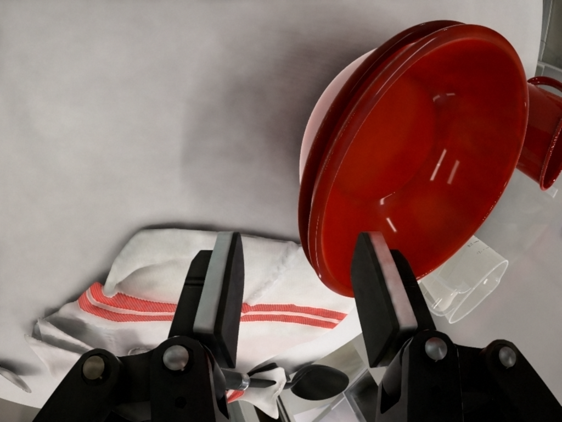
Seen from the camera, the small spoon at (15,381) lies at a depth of 15.5 cm.
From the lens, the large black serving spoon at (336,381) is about 38.2 cm away.
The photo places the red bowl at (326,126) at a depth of 9.3 cm.
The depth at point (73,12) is 7.8 cm.
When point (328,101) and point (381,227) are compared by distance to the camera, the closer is point (328,101).
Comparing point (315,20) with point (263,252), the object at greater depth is point (263,252).
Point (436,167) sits 18.6 cm from the camera.
